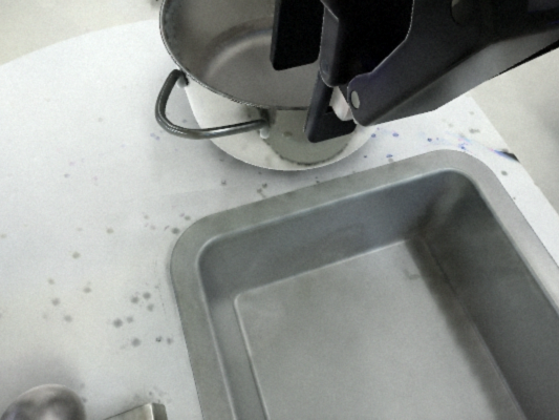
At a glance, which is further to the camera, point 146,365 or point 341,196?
point 341,196

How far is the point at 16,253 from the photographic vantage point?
0.705 feet

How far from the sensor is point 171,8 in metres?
0.22

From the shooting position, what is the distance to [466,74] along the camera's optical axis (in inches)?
3.51

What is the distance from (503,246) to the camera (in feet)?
0.73

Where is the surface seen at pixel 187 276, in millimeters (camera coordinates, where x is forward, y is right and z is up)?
(206, -45, -32)

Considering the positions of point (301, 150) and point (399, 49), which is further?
point (301, 150)

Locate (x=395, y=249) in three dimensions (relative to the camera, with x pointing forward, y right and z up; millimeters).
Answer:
(288, 81, -27)

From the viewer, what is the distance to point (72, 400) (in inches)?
5.55

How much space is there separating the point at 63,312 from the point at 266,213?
107 mm

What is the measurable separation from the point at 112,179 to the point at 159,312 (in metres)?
0.08

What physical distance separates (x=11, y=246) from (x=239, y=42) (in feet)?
0.59

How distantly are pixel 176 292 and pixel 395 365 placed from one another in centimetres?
14.0

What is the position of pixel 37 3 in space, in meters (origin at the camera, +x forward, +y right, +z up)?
(1.185, -0.662, 0.564)

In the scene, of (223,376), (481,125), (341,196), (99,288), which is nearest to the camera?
(223,376)

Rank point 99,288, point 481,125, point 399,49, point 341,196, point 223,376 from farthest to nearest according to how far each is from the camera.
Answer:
point 481,125, point 341,196, point 99,288, point 223,376, point 399,49

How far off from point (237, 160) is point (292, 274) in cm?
8.5

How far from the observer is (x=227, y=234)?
21.8 cm

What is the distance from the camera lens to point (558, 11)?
7.2 cm

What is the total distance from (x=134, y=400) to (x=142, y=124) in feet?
0.50

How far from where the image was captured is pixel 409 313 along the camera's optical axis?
0.27 m

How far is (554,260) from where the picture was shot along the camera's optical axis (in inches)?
8.24

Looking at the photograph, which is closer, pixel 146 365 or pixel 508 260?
pixel 146 365
